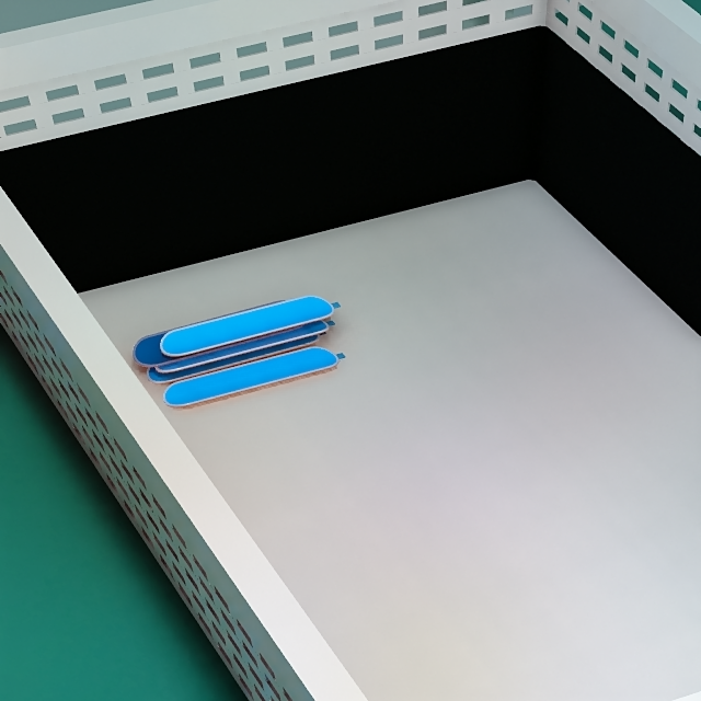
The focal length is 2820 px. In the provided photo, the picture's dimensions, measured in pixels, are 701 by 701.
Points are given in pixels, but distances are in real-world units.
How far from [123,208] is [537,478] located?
19.3 cm

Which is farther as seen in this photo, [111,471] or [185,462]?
[111,471]

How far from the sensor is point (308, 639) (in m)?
0.676

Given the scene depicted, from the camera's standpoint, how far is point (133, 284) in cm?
99.7

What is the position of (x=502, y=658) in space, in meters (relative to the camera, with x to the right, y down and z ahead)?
(0.044, 0.089, 0.813)

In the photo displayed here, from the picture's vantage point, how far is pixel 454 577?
0.846 metres

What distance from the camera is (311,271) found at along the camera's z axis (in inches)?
39.38

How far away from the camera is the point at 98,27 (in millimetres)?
962

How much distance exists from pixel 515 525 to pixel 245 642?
12.8cm

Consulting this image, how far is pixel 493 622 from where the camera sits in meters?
0.827

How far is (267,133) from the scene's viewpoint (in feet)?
3.285

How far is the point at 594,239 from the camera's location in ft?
3.320

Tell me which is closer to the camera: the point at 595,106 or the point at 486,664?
the point at 486,664

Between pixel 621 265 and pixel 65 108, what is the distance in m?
0.202

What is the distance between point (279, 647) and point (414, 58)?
1.267ft

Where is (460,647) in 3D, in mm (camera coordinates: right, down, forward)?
(32, 86, 818)
